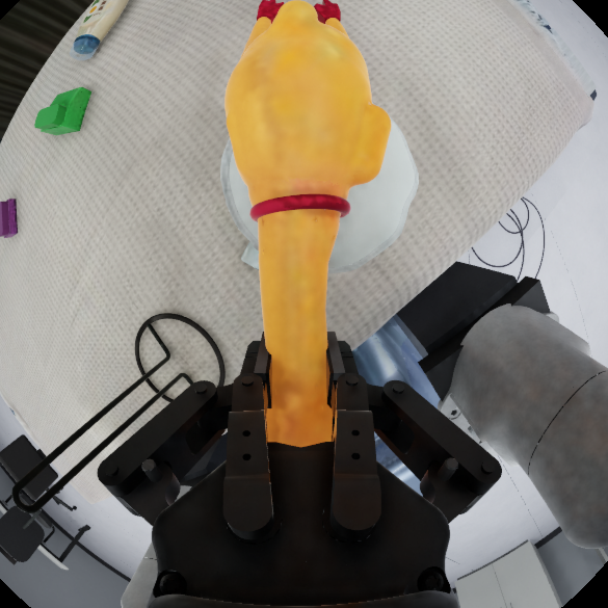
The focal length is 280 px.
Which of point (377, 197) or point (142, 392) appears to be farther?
point (142, 392)

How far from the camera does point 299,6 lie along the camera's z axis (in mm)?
73

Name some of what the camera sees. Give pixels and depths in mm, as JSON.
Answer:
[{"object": "green toy block", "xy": [59, 121], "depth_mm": 209}, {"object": "purple toy block", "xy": [8, 230], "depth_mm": 275}, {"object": "black toilet paper stand", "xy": [51, 495], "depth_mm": 97}, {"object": "orange rubber chicken", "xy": [290, 162], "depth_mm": 97}]

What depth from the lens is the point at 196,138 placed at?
25.1cm

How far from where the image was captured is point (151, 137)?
0.25 meters

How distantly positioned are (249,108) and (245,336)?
24.2cm

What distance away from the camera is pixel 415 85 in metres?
0.22

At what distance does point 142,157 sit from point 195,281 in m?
0.17

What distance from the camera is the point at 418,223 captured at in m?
0.26

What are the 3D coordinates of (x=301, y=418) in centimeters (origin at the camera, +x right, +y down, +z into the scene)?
(-0.1, 5.2, 11.9)

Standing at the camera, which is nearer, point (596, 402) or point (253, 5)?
point (596, 402)

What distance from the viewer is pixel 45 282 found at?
0.31 meters

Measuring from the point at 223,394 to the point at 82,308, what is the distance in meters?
0.35

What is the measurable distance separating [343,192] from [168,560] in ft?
0.47

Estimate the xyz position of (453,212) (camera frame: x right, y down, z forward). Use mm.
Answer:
(155, -93, 251)

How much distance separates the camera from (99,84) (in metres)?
0.23

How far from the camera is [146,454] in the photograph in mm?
71

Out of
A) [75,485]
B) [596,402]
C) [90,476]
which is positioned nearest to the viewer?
[596,402]
